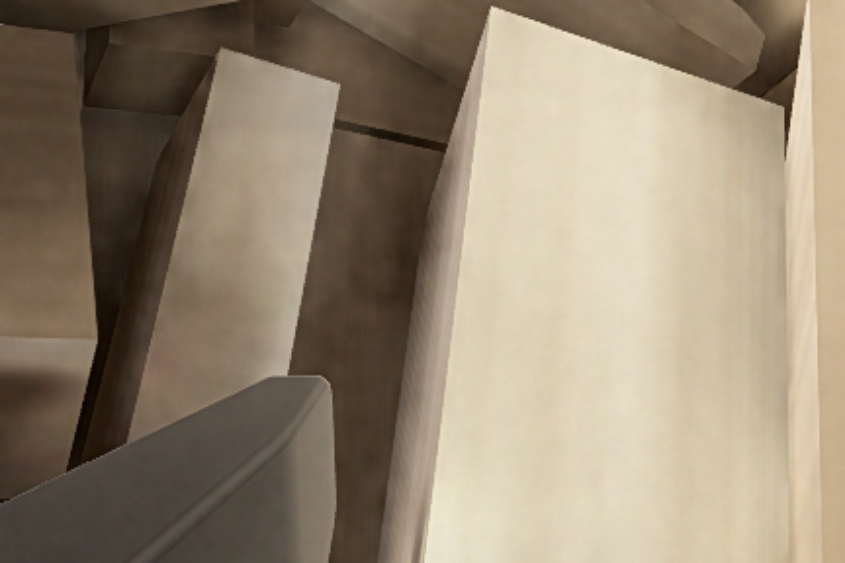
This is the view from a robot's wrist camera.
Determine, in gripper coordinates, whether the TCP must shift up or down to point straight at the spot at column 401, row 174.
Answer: down
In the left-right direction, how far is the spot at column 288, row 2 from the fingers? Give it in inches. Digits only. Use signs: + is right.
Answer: -2.1
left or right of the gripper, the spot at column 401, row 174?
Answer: left
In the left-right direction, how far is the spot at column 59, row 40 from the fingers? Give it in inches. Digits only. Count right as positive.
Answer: -3.0
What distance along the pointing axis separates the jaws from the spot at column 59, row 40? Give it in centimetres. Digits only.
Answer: 10.8
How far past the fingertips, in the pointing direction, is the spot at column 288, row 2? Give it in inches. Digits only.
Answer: 6.5
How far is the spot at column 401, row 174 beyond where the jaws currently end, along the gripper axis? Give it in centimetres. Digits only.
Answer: 16.4
